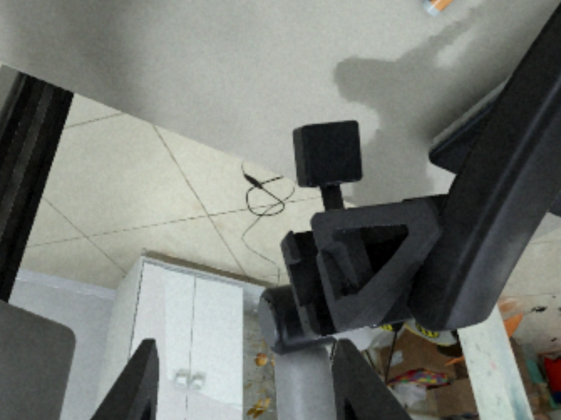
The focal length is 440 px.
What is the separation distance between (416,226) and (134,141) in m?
1.47

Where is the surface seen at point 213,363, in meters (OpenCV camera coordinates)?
(-0.311, 0.711, 1.957)

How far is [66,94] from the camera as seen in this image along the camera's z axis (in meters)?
0.75

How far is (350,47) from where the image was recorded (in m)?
0.35

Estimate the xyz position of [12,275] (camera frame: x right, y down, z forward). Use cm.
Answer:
(-35.9, 8.7, 54.6)

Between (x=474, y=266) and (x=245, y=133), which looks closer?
(x=474, y=266)

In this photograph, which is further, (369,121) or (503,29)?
(369,121)

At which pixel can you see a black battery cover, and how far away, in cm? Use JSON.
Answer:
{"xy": [560, 69], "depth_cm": 13.7}

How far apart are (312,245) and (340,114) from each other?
6.76 inches

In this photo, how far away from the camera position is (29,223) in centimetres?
59.6

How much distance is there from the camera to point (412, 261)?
199 millimetres

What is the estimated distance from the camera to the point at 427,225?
0.19 m

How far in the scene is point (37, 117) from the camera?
0.68m

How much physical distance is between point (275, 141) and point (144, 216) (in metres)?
1.58

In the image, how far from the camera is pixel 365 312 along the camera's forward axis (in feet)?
0.73

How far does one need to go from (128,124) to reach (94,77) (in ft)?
3.85

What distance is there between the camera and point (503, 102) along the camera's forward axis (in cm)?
15.5

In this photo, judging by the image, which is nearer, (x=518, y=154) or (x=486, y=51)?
(x=518, y=154)
